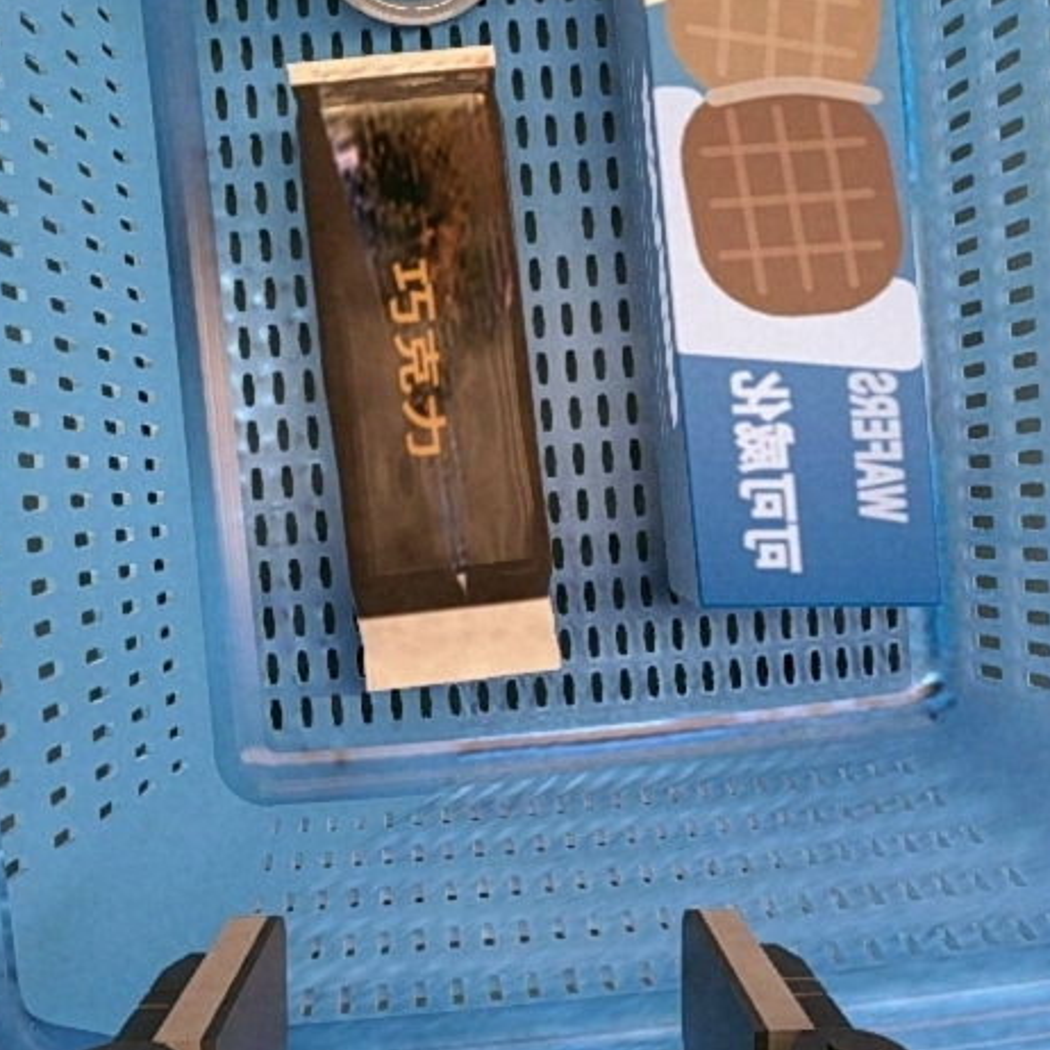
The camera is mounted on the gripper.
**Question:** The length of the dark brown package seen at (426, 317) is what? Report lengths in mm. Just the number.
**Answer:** 142

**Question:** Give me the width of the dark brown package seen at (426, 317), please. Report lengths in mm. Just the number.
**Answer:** 46

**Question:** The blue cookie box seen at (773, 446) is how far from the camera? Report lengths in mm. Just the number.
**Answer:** 224

